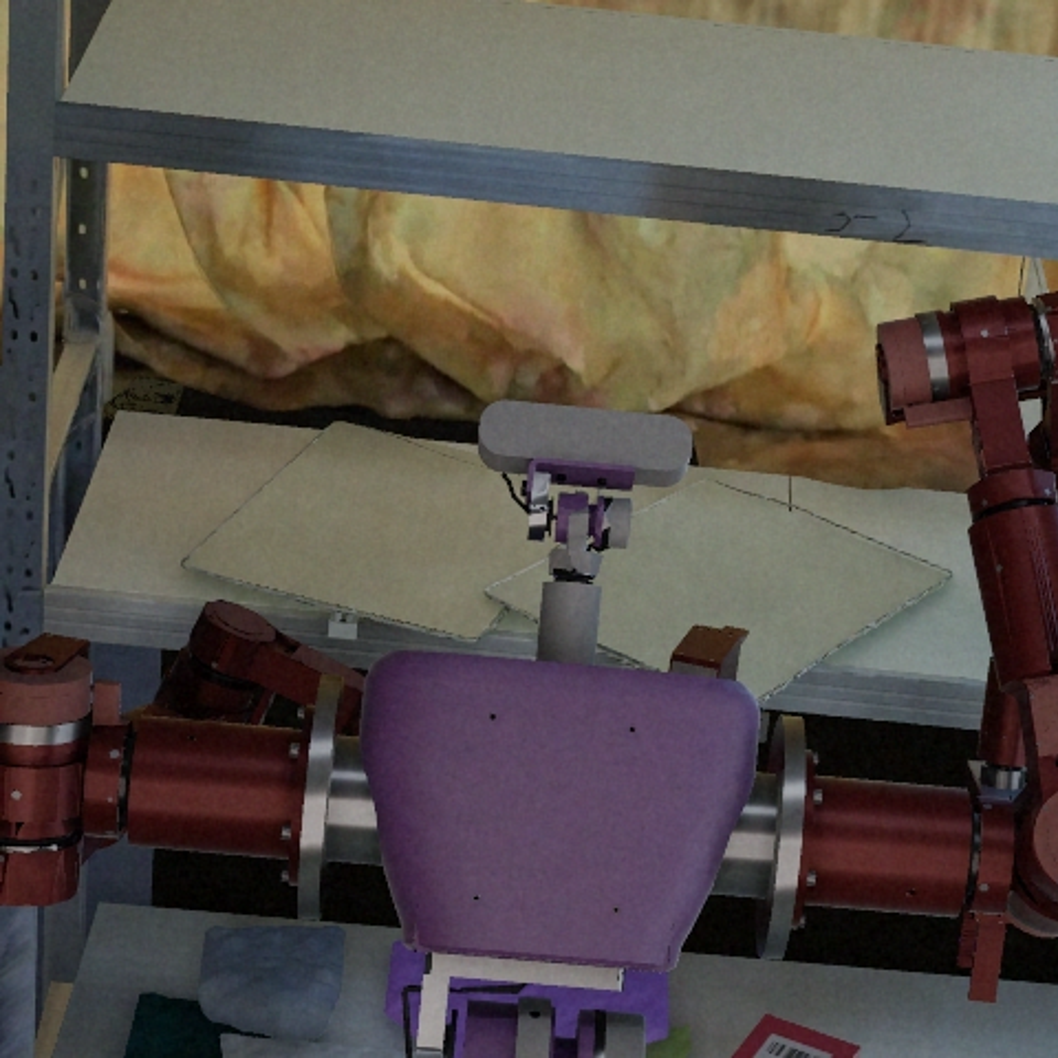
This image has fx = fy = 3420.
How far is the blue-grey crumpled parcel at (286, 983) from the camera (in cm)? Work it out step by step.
Actual size ≈ 14.8 cm
Endpoints: (198, 983), (341, 983)
Size in the image = 341 - 198 = 143 px
Distance = focal length · actual size / size in the image = 3420 · 14.8 / 143 = 354.0 cm
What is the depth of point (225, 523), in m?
3.27
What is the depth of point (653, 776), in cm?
238.4
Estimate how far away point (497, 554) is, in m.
3.28
